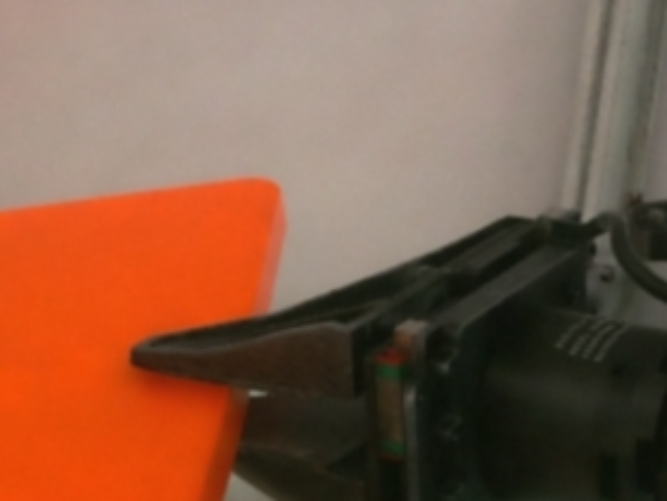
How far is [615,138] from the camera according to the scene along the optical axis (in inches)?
45.08

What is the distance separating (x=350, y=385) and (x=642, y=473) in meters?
0.082

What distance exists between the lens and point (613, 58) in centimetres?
113.4

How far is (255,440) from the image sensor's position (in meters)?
0.786

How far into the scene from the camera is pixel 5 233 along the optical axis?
94.5cm

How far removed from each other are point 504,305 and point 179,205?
205mm

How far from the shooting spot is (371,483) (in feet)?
2.499

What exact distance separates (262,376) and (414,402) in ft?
0.162

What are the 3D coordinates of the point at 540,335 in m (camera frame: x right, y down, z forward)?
(0.057, 0.023, 0.764)

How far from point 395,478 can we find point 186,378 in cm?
6.8

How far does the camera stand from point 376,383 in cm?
75.1

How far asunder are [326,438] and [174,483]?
77 mm

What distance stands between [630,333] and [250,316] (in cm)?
11.6

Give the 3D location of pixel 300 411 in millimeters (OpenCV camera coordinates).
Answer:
(-10, 47, 804)

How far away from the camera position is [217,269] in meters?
0.874

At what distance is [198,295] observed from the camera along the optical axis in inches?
33.61

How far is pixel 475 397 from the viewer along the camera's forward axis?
761mm

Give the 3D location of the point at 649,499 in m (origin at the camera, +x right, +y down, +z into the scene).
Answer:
(0.084, 0.066, 0.741)
